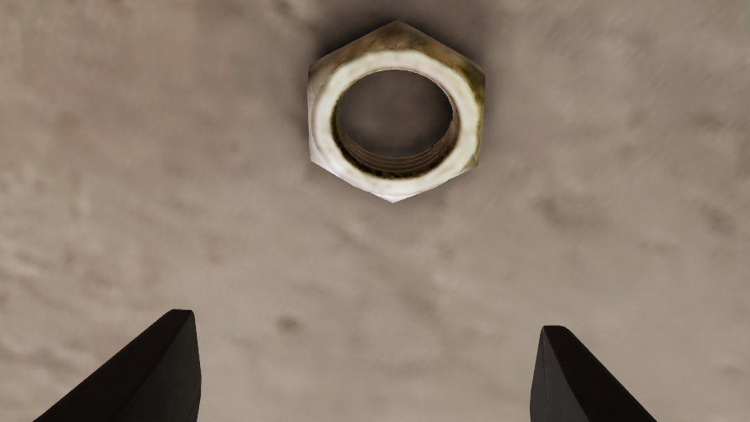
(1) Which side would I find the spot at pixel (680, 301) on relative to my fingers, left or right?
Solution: right
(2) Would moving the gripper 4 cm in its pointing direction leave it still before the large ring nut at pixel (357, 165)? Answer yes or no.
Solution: yes
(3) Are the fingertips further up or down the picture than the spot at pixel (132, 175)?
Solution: down
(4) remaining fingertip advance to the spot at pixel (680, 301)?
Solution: 3.1 in
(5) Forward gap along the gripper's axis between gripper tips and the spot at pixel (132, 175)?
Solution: 3.2 in
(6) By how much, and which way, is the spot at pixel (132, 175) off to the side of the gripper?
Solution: 2.2 in to the left
